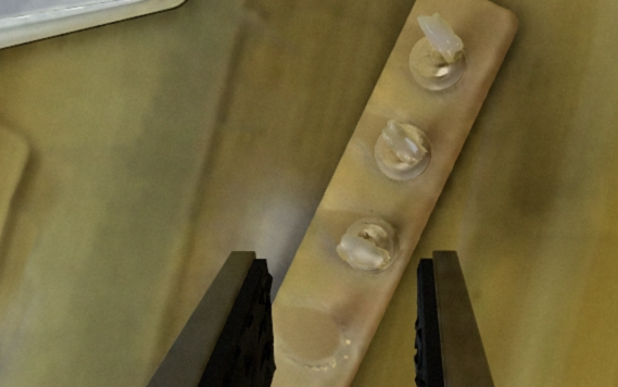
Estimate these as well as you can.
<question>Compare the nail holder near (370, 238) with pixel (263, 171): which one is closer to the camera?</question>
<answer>the nail holder near (370, 238)</answer>
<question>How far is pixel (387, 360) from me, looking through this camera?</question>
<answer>approximately 6 in</answer>
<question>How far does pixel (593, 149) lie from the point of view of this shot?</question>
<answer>approximately 6 in</answer>
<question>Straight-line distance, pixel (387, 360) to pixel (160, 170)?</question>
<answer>approximately 3 in</answer>
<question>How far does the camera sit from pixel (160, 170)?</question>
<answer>approximately 6 in</answer>
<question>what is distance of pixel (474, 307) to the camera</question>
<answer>approximately 6 in</answer>
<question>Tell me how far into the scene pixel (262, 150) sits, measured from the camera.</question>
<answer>approximately 6 in</answer>
